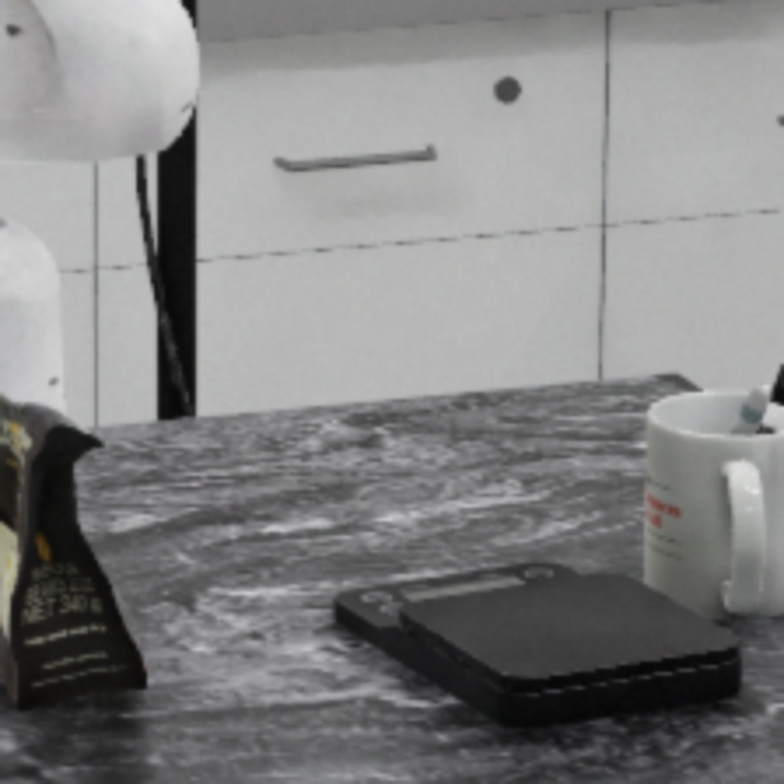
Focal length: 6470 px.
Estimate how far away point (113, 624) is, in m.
3.08
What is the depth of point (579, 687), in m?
3.04
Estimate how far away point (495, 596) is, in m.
3.14
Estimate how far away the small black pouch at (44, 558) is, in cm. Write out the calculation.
Actual span ≈ 14.4 cm
Edges: (15, 403), (71, 699)
Apparent span = √((71 − 15)² + (699 − 403)²) = 301 px
Depth = focal length × actual span ÷ apparent span = 6470 × 14.4 ÷ 301 = 309.5 cm
